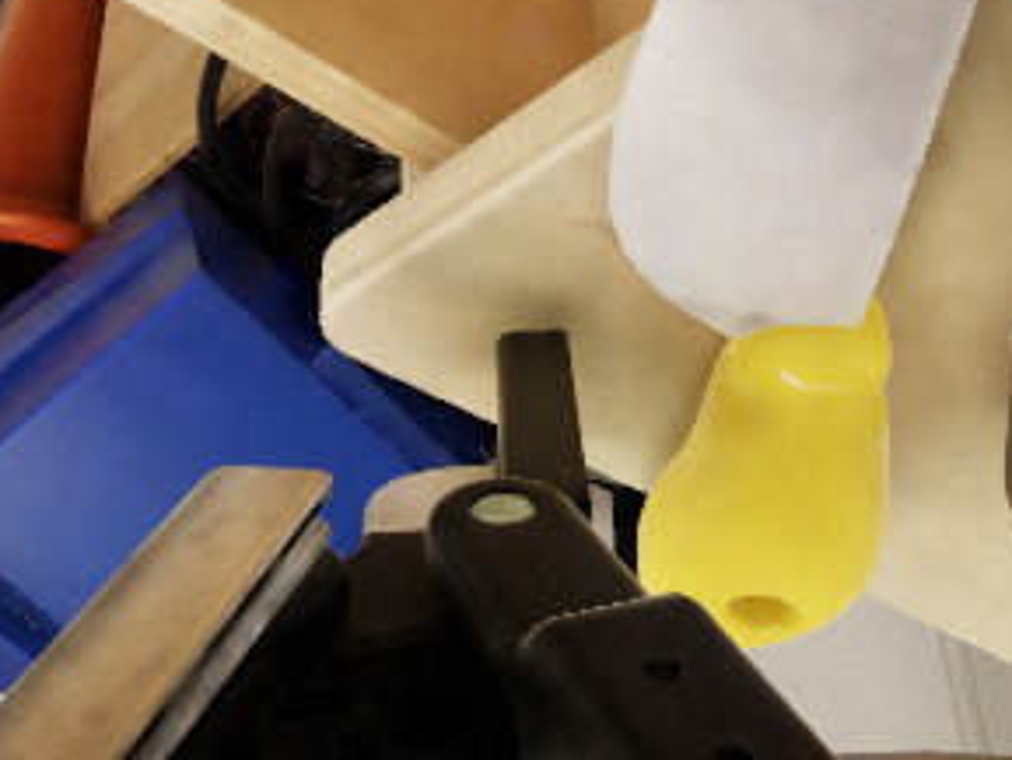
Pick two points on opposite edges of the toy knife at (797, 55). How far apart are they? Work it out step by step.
Physical size ≈ 2.5 cm
Endpoints: (648, 18), (945, 93)
Size in the image = √((945 − 648)² + (93 − 18)²) = 306 px
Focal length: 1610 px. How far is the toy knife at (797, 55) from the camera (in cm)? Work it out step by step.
Distance = focal length × physical size / size in the image = 1610 × 2.5 / 306 = 13.2 cm
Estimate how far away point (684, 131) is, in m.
0.14
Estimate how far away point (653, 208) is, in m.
0.14
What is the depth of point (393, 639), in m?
0.12
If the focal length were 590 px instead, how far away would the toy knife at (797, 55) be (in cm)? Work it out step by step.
Distance = focal length × physical size / size in the image = 590 × 2.5 / 306 = 4.8 cm
